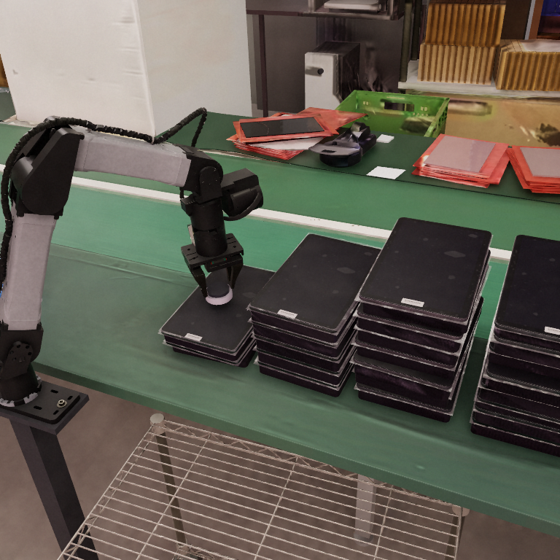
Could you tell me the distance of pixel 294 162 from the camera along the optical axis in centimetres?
184.6

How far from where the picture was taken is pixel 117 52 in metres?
1.959

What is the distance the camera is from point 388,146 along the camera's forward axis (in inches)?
76.01

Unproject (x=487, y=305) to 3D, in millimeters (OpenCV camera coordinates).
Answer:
(416, 50, 1217)

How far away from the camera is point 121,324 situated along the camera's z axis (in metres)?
1.214

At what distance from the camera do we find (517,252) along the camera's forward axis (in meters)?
0.946

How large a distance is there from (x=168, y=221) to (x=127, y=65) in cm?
70.7

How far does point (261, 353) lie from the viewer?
3.443 ft

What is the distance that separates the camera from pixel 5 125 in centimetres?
224.1

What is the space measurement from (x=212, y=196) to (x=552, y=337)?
550mm

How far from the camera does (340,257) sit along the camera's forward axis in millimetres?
1084

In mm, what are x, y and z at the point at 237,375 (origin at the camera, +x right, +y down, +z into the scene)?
(-76, 170, 1082)

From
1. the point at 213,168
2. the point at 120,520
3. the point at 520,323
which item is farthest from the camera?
the point at 120,520

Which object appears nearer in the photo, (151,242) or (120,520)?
(151,242)

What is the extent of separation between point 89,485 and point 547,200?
150.7cm

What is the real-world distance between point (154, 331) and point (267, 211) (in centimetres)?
52.9

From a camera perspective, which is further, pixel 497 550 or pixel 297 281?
pixel 497 550
